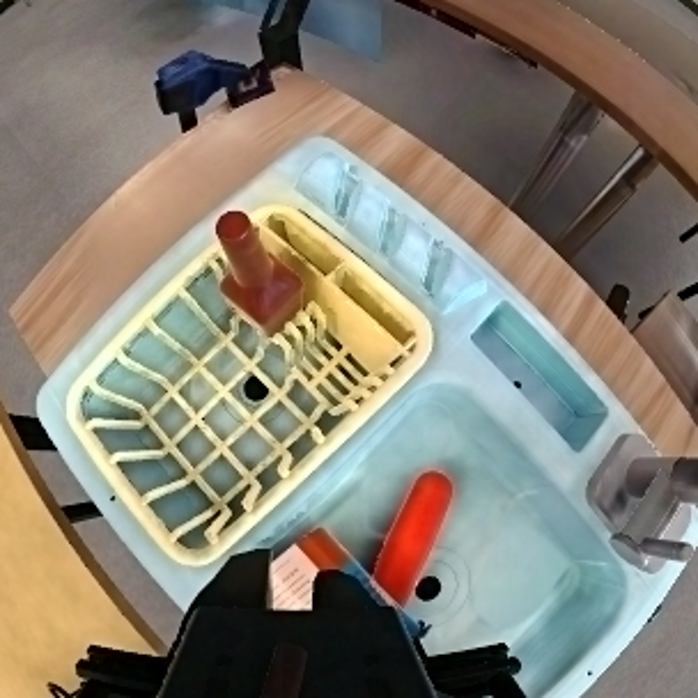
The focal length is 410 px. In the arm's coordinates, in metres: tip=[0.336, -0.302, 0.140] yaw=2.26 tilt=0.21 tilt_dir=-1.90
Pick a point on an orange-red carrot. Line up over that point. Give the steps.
Orange-red carrot: pixel (414, 552)
Where the gripper would land: (312, 534)
Offset right in the picture ≈ 0.058 m
Offset up in the picture ≈ -0.016 m
Picture right, in the arm's axes = (cos(yaw), sin(yaw)) = (cos(2.26), sin(2.26)) = (-0.636, 0.772)
Picture up, in the arm's axes = (-sin(yaw), cos(yaw)) = (-0.772, -0.636)
Move = offset right · picture right + offset up · picture up = 0.058 · (-0.636, 0.772) + (-0.016) · (-0.772, -0.636) = (-0.025, 0.055) m
New position = tip + move = (0.336, -0.302) + (-0.025, 0.055) = (0.311, -0.247) m
Length of the move = √((-0.025)² + 0.055²) = 0.060 m
Lined up before the move (within 0.02 m)? 0.060 ≥ 0.02, so no
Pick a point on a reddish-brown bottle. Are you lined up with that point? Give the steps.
Reddish-brown bottle: pixel (276, 304)
Where the gripper would land: (312, 534)
Offset right in the picture ≈ -0.016 m
Offset up in the picture ≈ 0.118 m
Picture right, in the arm's axes = (cos(yaw), sin(yaw)) = (cos(2.26), sin(2.26)) = (-0.636, 0.772)
Picture up, in the arm's axes = (-sin(yaw), cos(yaw)) = (-0.772, -0.636)
Move = offset right · picture right + offset up · picture up = -0.016 · (-0.636, 0.772) + 0.118 · (-0.772, -0.636) = (-0.081, -0.087) m
New position = tip + move = (0.336, -0.302) + (-0.081, -0.087) = (0.255, -0.389) m
Length of the move = √((-0.081)² + (-0.087)²) = 0.119 m
Lined up (within 0.02 m)? 0.119 ≥ 0.02, so no
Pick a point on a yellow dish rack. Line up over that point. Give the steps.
Yellow dish rack: pixel (357, 311)
Where the gripper would land: (312, 534)
Offset right in the picture ≈ 0.025 m
Offset up in the picture ≈ 0.115 m
Picture right, in the arm's axes = (cos(yaw), sin(yaw)) = (cos(2.26), sin(2.26)) = (-0.636, 0.772)
Picture up, in the arm's axes = (-sin(yaw), cos(yaw)) = (-0.772, -0.636)
Move = offset right · picture right + offset up · picture up = 0.025 · (-0.636, 0.772) + 0.115 · (-0.772, -0.636) = (-0.105, -0.054) m
New position = tip + move = (0.336, -0.302) + (-0.105, -0.054) = (0.231, -0.356) m
Length of the move = √((-0.105)² + (-0.054)²) = 0.118 m
Lined up before the move (within 0.02 m)? 0.118 ≥ 0.02, so no
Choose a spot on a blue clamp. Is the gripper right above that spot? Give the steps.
Blue clamp: pixel (205, 72)
Where the gripper would land: (312, 534)
Offset right in the picture ≈ -0.089 m
Offset up in the picture ≈ 0.364 m
Picture right, in the arm's axes = (cos(yaw), sin(yaw)) = (cos(2.26), sin(2.26)) = (-0.636, 0.772)
Picture up, in the arm's axes = (-sin(yaw), cos(yaw)) = (-0.772, -0.636)
Move = offset right · picture right + offset up · picture up = -0.089 · (-0.636, 0.772) + 0.364 · (-0.772, -0.636) = (-0.224, -0.300) m
New position = tip + move = (0.336, -0.302) + (-0.224, -0.300) = (0.112, -0.602) m
Length of the move = √((-0.224)² + (-0.300)²) = 0.374 m
Lined up (within 0.02 m)? 0.374 ≥ 0.02, so no
